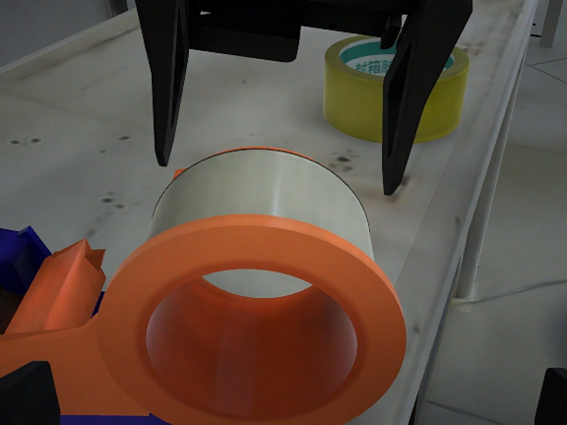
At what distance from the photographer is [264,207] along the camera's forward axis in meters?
0.17

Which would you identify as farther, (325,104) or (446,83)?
(325,104)

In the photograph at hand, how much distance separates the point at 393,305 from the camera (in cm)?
16.4

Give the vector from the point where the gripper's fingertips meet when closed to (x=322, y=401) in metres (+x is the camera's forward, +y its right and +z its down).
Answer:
(0.076, 0.010, 0.026)

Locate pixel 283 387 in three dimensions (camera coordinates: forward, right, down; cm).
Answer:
(20.0, 0.0, 5.8)

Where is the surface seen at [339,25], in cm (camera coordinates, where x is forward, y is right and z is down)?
(29.7, 2.8, -9.3)

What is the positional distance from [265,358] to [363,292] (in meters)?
0.07

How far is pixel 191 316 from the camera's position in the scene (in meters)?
0.21

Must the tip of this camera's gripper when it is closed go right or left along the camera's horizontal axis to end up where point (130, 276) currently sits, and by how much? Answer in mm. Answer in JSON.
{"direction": "left", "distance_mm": 43}

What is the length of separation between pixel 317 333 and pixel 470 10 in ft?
0.45

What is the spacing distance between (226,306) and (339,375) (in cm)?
6.0

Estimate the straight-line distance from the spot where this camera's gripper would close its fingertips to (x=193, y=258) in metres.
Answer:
0.06

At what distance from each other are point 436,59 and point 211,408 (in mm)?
153

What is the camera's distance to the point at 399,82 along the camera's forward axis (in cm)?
27.4

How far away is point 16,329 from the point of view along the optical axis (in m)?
0.20

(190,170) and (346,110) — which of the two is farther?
(346,110)

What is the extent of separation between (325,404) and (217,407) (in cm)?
3.5

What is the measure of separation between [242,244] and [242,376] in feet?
0.23

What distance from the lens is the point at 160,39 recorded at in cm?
22.7

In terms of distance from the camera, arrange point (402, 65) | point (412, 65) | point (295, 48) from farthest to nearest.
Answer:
point (295, 48) > point (402, 65) > point (412, 65)

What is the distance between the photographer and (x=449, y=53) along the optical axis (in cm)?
23.3

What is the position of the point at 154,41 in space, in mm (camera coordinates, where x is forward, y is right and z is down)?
(227, -49, -65)

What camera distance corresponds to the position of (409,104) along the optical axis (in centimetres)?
23.3

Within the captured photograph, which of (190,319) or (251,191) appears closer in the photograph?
(251,191)

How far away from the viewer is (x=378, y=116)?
0.38 meters

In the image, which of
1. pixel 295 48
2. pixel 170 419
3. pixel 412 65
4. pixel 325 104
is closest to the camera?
pixel 170 419

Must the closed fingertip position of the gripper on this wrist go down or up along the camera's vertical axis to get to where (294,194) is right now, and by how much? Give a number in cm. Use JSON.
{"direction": "up", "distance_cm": 3.8}
